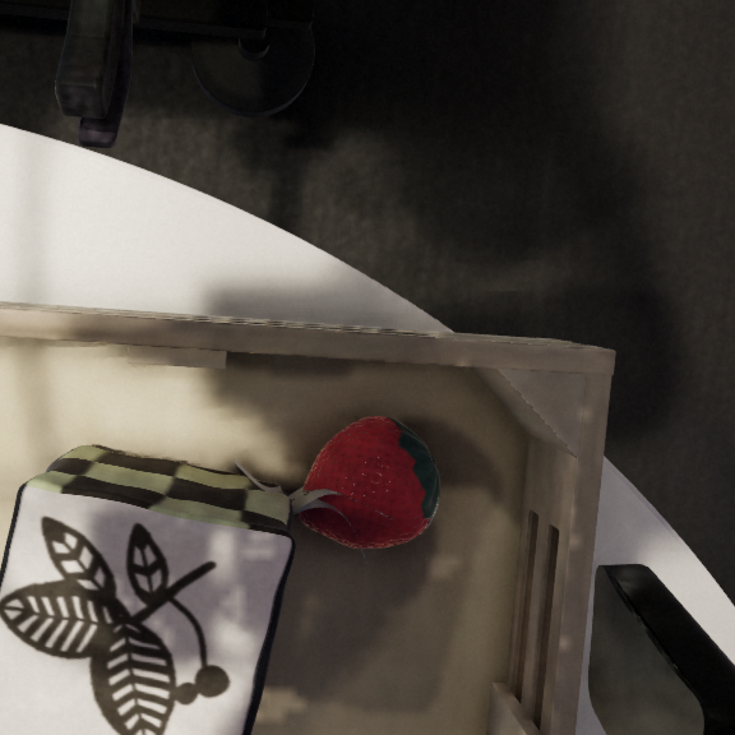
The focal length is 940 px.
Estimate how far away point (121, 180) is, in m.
0.336
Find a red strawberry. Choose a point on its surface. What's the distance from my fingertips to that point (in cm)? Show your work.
Where the fingertips would meet: pixel (288, 579), depth ≈ 14.6 cm
Red strawberry: pixel (371, 472), depth ≈ 30.8 cm
Ahead = object depth − fingertip depth = 30.8 − 14.6 = 16.2 cm
Right of the fingertips ≈ 2.5 cm
Down from the fingertips ≈ 0.2 cm
Distance = √(ahead² + right² + down²) = √(16.2² + 2.5² + 0.2²) = 16.4 cm
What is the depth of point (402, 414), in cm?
34.7
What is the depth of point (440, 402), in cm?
34.8
